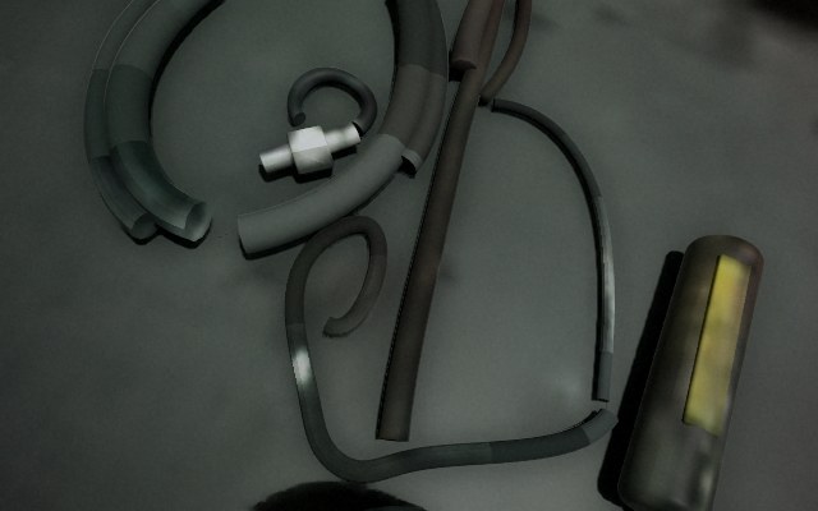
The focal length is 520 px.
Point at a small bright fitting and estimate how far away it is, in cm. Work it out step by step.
Pixel: (315, 143)
Edge pixels: (262, 161), (360, 139)
Size in the image = √((360 − 262)² + (161 − 139)²) = 100 px
Physical size ≈ 3.4 cm
Depth = focal length × physical size / size in the image = 520 × 3.4 / 100 = 17.7 cm
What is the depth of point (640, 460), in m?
0.139
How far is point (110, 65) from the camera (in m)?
0.184
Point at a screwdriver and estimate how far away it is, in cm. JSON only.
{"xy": [694, 322], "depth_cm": 15.2}
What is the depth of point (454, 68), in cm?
20.1
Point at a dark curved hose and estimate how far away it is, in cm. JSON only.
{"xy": [116, 61], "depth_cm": 18.2}
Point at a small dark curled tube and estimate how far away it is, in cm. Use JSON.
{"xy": [300, 87], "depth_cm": 19.3}
